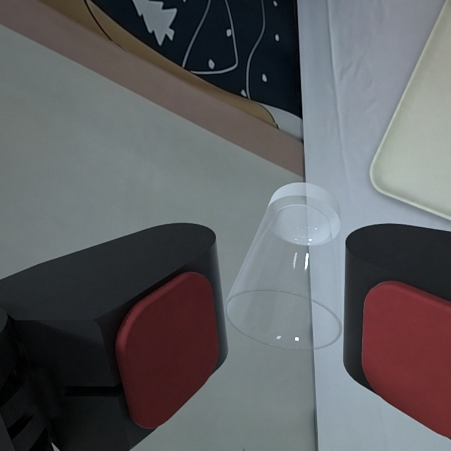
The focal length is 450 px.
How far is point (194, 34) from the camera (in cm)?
53.0
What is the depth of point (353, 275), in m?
0.111
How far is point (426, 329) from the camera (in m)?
0.096
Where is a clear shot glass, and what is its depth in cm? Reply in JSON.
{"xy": [274, 286], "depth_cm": 11.3}
